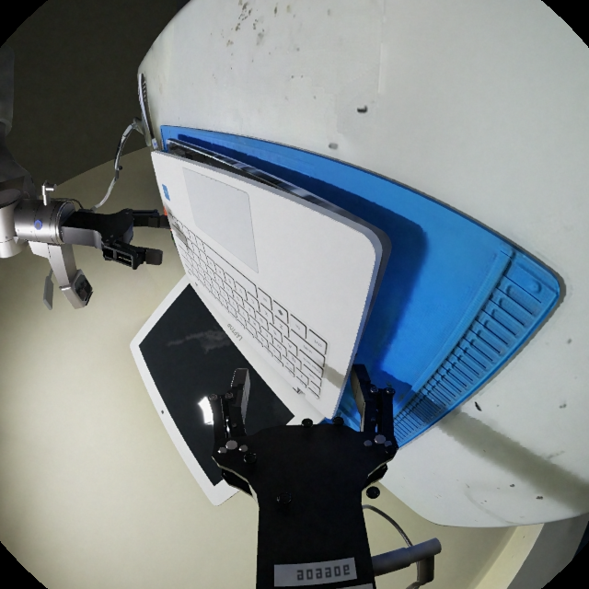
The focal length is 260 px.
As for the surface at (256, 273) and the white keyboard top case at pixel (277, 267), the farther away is the surface at (256, 273).
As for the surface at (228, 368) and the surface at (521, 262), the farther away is the surface at (228, 368).
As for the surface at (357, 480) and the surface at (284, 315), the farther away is the surface at (284, 315).
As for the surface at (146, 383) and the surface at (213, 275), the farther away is the surface at (146, 383).
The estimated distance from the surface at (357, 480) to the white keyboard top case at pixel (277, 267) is 12.5cm.
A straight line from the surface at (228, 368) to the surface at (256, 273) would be 16.3cm long.
